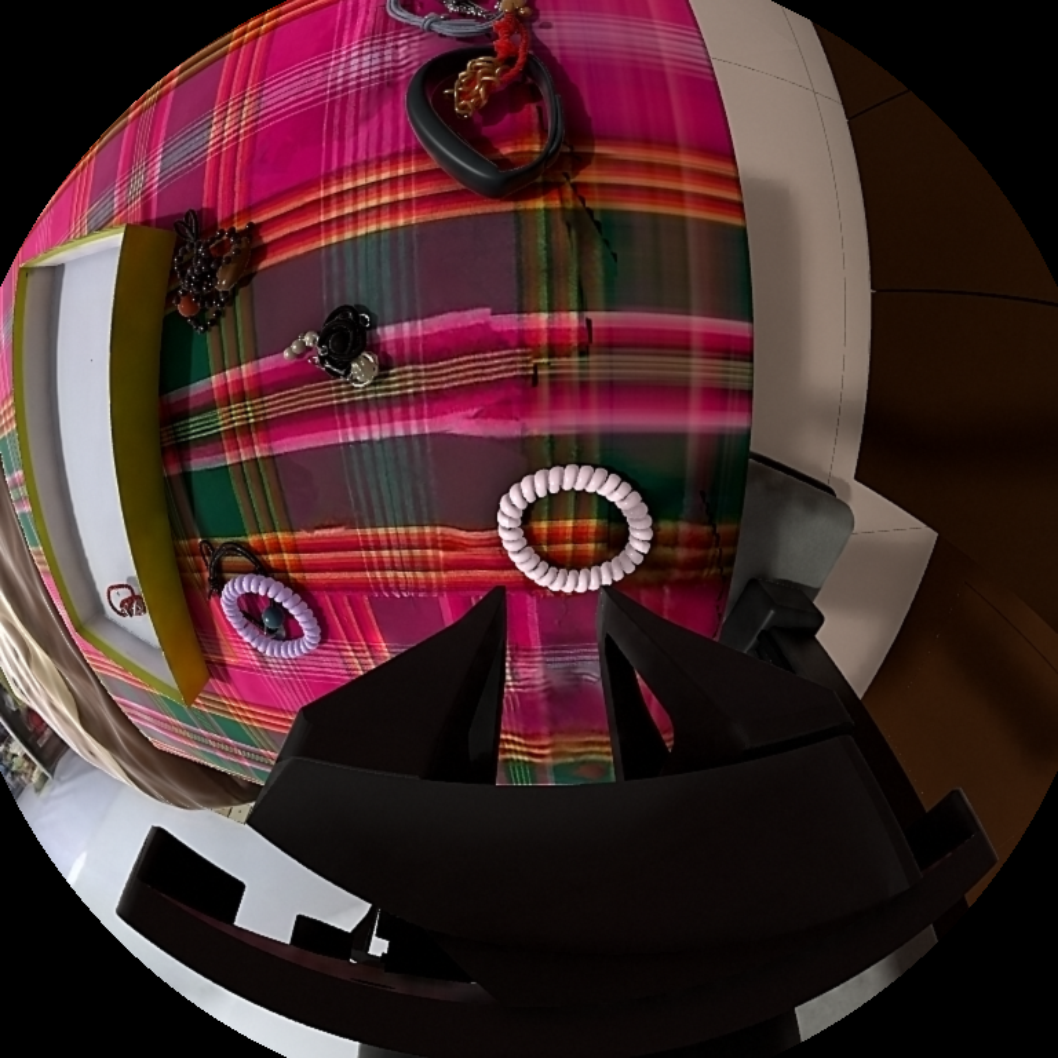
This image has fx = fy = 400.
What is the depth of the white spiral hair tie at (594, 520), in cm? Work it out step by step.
Physical size ≈ 5.5 cm
Edge pixels: (508, 552), (643, 502)
Apparent size = √((643 - 508)² + (552 - 502)²) = 144 px
Depth = focal length · physical size / apparent size = 400 · 5.5 / 144 = 15.3 cm
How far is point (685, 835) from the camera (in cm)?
2.8
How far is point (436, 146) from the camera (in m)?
0.081
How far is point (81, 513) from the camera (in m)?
0.156
